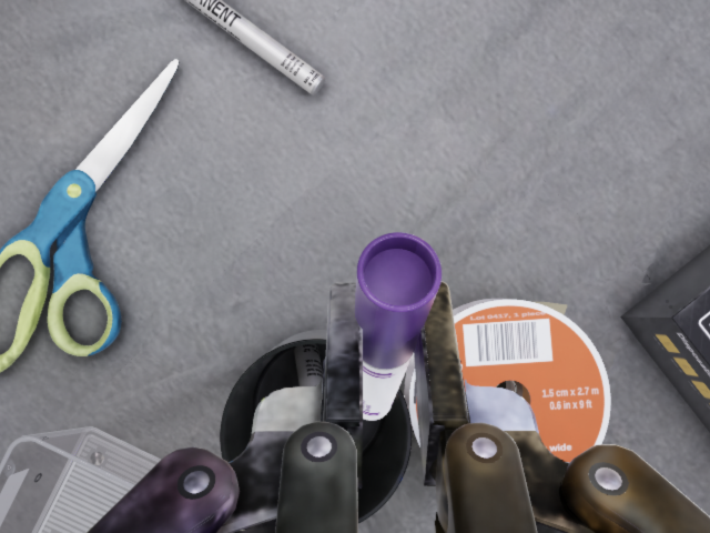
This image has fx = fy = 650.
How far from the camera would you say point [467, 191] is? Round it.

0.39 metres

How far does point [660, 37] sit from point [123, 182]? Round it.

0.34 metres

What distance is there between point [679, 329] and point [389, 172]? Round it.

0.18 metres

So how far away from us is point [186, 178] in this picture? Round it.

0.38 metres

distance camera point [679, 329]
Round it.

0.34 metres

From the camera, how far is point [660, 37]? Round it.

0.40 metres

